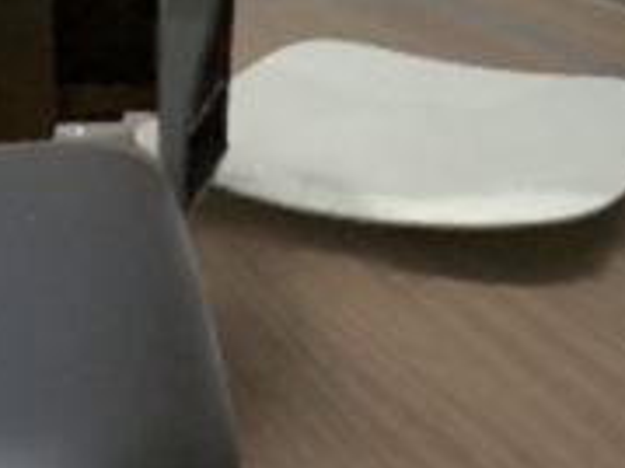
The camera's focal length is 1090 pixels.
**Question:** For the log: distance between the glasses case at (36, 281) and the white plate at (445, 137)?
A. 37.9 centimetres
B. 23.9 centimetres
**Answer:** A

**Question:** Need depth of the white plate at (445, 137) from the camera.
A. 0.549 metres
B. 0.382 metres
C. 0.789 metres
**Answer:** A

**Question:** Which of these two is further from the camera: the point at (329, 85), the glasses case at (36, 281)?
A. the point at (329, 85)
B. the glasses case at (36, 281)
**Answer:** A

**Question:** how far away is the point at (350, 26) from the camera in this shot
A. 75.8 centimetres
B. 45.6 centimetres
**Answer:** A

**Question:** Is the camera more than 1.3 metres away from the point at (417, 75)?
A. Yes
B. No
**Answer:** B

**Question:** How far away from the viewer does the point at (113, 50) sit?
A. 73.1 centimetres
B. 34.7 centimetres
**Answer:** B

